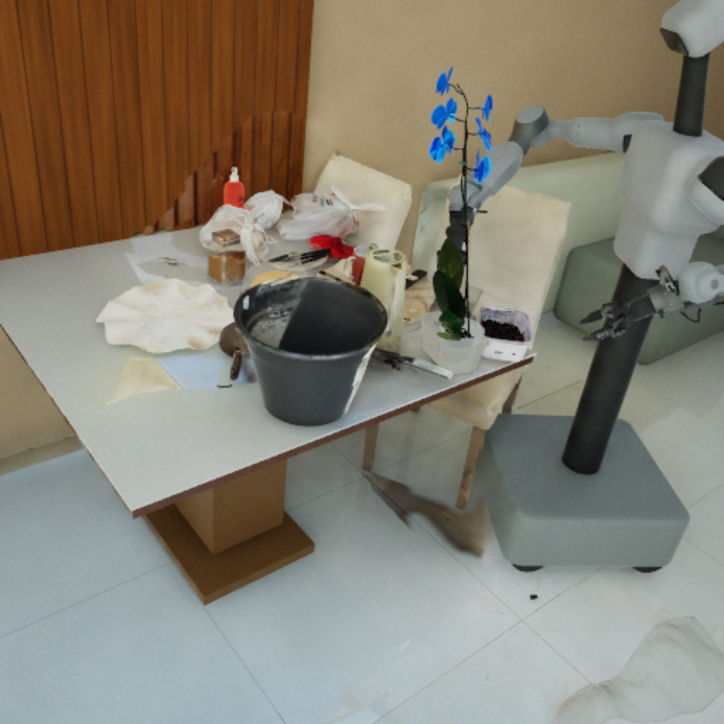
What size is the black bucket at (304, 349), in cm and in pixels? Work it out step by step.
Actual size ≈ 30.8 cm
Opposite edges: (254, 367), (388, 320)
Size in pixels = √((388 - 254)² + (367 - 320)²) = 142 px
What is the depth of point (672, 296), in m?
1.729
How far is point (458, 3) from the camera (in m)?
2.849
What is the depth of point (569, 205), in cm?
260.0
